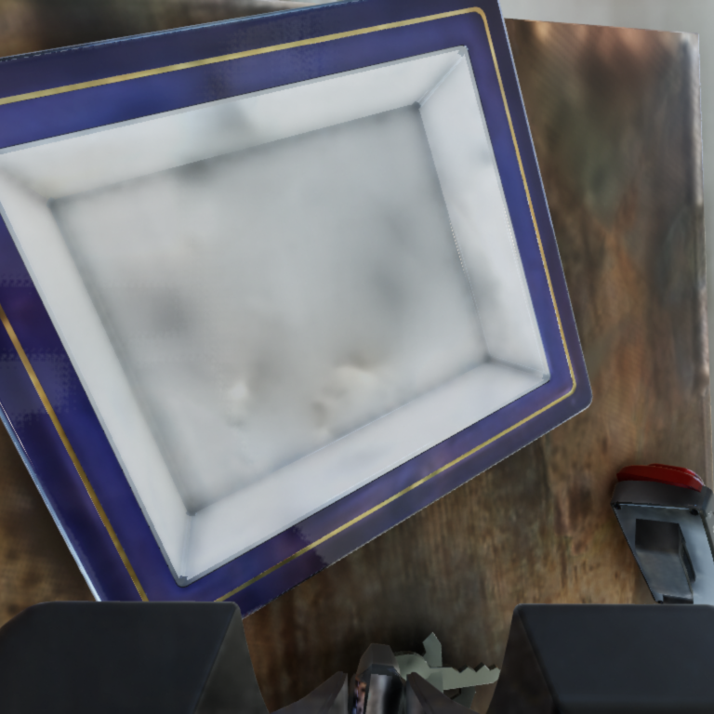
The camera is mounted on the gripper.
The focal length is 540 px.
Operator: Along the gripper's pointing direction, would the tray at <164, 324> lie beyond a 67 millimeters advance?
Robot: No
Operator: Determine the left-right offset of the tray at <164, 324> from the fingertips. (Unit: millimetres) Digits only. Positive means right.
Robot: -57
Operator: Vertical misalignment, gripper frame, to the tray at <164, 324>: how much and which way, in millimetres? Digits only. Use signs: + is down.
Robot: -89
